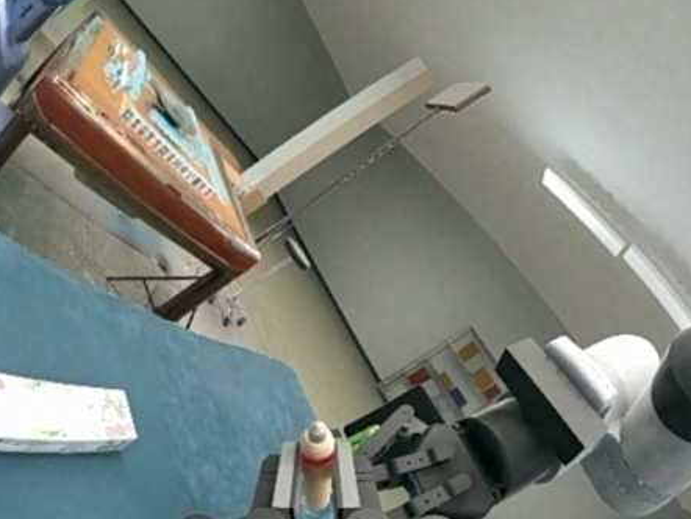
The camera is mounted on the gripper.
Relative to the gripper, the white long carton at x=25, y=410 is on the left.
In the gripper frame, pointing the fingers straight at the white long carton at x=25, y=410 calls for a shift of 9.9 inches to the left and 2.9 inches down.
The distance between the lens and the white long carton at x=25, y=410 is 8.0 inches.
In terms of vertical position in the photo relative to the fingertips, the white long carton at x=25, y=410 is further up.
